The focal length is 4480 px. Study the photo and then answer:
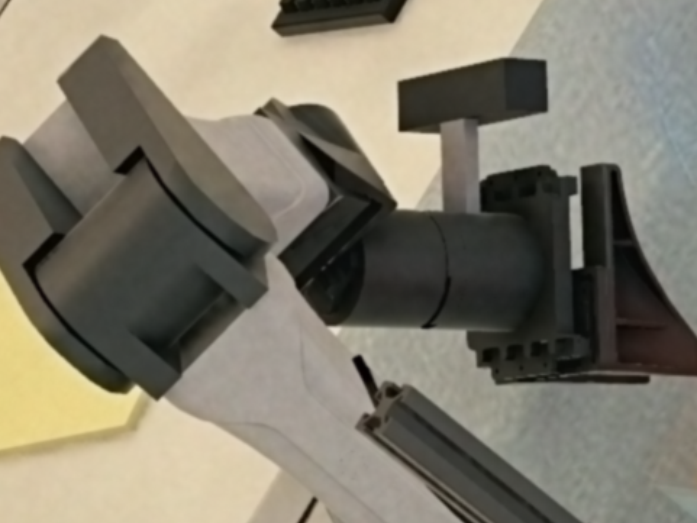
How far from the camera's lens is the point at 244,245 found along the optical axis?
1.794 metres

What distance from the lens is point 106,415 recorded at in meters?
2.678

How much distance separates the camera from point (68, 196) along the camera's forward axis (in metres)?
1.872

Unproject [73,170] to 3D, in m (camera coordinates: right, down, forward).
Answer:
(-0.115, -0.038, 1.872)

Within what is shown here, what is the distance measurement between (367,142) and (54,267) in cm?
86.2

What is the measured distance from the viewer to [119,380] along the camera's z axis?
1.813 m

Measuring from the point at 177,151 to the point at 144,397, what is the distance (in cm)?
87.3

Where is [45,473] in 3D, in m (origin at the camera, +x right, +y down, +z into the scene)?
(-0.183, 0.128, 2.711)

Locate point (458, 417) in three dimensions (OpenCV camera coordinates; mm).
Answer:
(56, 80, 2286)

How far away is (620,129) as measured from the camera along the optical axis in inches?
91.97

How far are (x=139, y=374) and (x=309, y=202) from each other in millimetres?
222

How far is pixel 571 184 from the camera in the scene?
214.5 centimetres

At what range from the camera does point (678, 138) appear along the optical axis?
232.8 centimetres

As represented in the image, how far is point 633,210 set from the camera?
2.315 m

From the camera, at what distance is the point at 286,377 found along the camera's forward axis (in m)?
1.814

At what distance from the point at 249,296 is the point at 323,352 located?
43 millimetres

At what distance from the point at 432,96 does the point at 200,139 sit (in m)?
0.339
